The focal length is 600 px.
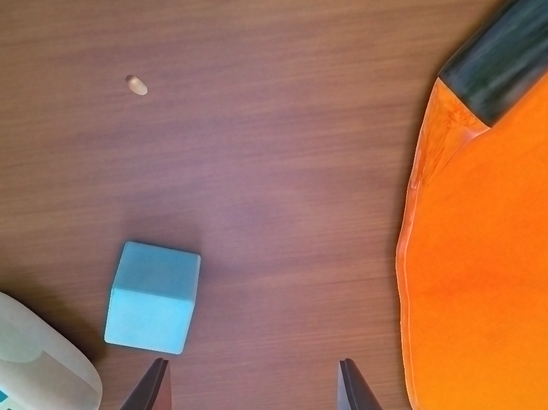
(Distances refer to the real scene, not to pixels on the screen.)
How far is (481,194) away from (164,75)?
0.318ft

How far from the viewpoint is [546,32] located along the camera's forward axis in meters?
0.141

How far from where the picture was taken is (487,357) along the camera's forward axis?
0.216 m

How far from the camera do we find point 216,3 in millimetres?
146

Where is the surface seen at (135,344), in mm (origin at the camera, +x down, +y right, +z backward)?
(42, -42, -181)

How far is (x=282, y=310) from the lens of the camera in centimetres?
20.6

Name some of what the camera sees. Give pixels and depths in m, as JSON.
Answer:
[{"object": "blue cube", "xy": [163, 276], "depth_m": 0.177}]

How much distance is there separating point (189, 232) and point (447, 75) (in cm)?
8.9

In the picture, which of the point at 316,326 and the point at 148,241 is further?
the point at 316,326

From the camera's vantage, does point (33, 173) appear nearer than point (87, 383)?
Yes

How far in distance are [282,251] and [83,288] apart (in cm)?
6.8

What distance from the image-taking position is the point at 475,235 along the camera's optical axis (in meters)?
0.185

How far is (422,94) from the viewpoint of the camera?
16.1 cm

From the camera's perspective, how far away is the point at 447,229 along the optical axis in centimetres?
18.1

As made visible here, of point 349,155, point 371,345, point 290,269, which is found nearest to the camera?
point 349,155

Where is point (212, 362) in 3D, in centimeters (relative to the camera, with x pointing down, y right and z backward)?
(5.8, -2.3, -22.0)

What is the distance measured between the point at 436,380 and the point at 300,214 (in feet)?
0.294

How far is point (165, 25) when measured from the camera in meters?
0.149
